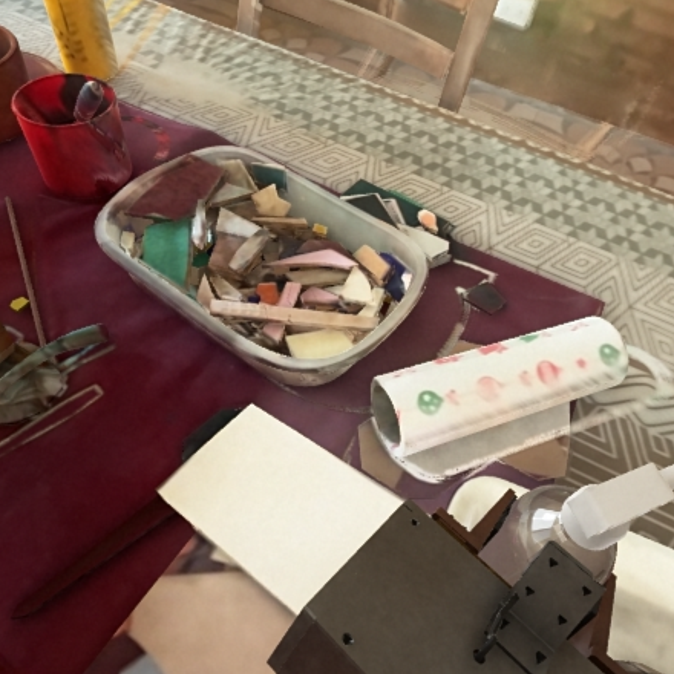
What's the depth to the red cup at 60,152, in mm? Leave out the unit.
547
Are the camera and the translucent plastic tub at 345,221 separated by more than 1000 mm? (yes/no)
No
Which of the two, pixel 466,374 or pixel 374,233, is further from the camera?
pixel 374,233
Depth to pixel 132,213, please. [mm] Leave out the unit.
527
